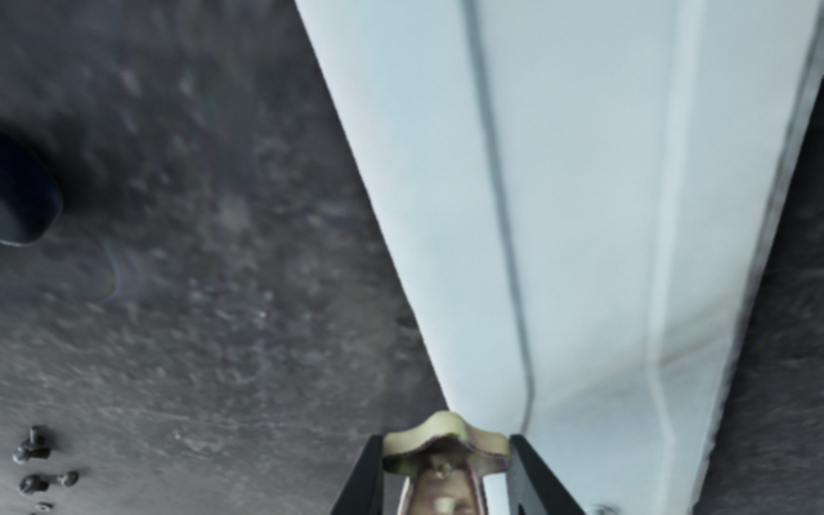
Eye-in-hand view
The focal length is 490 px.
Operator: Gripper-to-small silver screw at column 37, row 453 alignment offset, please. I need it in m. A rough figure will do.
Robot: left 0.20 m, down 0.11 m
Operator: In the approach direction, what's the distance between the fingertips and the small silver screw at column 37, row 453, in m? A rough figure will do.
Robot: 0.09 m
